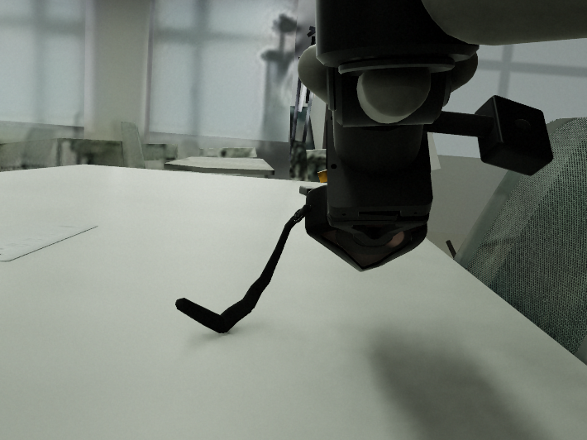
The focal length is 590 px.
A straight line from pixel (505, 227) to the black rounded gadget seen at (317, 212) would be 492 millimetres long.
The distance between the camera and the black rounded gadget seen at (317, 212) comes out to 457 millimetres.
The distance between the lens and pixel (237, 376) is 401 millimetres.
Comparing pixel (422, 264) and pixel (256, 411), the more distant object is pixel (422, 264).
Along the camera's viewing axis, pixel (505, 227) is 854 millimetres out.
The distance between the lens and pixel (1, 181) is 1561 millimetres.
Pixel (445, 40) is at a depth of 208 millimetres.
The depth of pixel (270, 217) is 1257 millimetres.
